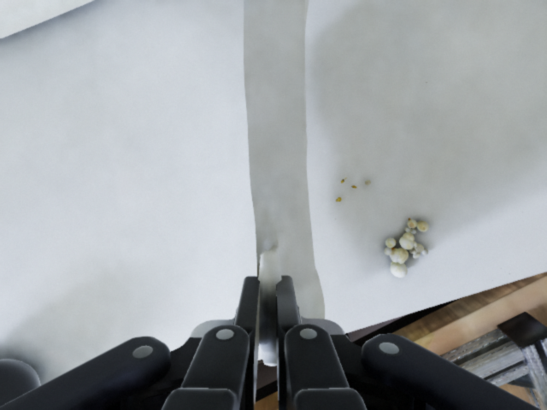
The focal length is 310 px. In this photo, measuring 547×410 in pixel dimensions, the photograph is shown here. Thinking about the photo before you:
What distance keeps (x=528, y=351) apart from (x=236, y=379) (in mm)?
423

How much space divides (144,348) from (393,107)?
0.303m

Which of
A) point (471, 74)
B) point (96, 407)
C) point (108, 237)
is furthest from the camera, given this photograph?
point (108, 237)

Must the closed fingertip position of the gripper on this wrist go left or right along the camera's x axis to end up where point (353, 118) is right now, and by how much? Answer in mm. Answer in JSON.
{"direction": "right", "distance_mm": 80}

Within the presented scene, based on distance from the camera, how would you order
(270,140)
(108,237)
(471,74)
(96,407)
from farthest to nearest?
(108,237) → (471,74) → (270,140) → (96,407)

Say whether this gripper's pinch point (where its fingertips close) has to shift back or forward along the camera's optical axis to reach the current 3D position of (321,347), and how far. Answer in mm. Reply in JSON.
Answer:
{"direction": "back", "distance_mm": 51}

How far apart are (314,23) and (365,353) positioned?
288 mm

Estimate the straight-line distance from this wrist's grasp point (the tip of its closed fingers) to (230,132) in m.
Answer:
0.214

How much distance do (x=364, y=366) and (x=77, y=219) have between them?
337 mm

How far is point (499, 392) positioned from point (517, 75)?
34.7cm

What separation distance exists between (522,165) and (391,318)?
0.720 ft

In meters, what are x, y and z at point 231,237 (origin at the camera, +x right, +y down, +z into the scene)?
(-0.046, 0.036, 0.334)

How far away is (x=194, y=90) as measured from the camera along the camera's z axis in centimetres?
29.1

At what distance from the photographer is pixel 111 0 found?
268mm

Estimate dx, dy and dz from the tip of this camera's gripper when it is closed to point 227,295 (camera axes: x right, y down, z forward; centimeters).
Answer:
(-5.1, 6.6, 23.0)

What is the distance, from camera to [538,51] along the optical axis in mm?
293

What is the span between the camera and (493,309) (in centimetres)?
37.0

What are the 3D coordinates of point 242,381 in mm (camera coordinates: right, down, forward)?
(-7, 37, 65)

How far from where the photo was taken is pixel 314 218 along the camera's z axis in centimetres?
33.1

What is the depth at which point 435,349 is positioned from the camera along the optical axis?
0.383m

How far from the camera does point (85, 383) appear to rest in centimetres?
6.2

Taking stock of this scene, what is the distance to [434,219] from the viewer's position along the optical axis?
0.337 m

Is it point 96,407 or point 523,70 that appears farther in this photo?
point 523,70

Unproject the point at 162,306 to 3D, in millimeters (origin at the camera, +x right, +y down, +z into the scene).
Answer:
(-127, 116, 354)

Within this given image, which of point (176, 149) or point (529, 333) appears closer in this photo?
point (176, 149)

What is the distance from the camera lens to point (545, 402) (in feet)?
1.198

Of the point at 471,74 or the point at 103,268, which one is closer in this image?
the point at 471,74
